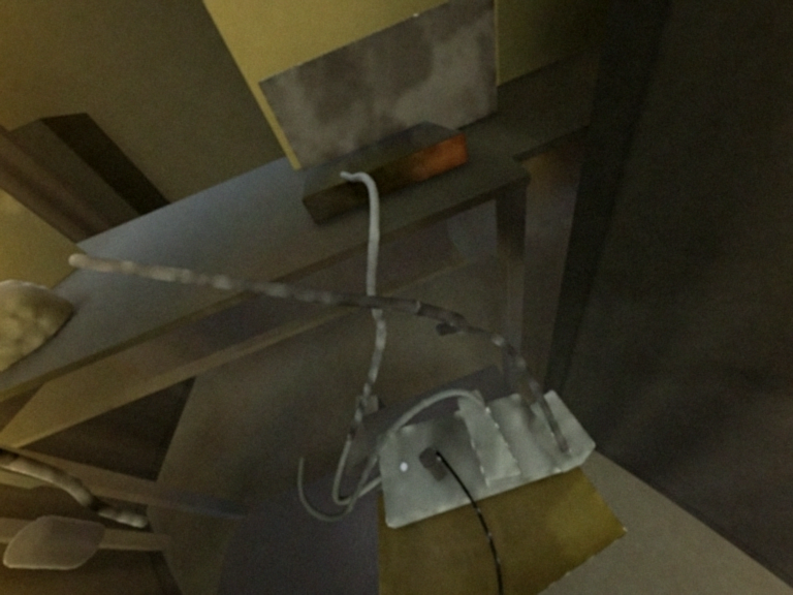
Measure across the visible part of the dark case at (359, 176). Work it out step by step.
Actual size ≈ 22.2 cm
Opposite edges: (301, 201), (464, 133)
Size in the image = √((464 - 301)² + (201 - 133)²) = 177 px
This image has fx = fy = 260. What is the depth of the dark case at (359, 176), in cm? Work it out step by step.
Distance from the camera = focal length · actual size / size in the image = 260 · 22.2 / 177 = 32.6 cm
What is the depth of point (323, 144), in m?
0.441
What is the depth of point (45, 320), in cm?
34.7
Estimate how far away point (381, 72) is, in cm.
40.2
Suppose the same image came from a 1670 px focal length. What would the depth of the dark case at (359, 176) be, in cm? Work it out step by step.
Distance from the camera = focal length · actual size / size in the image = 1670 · 22.2 / 177 = 209.5 cm
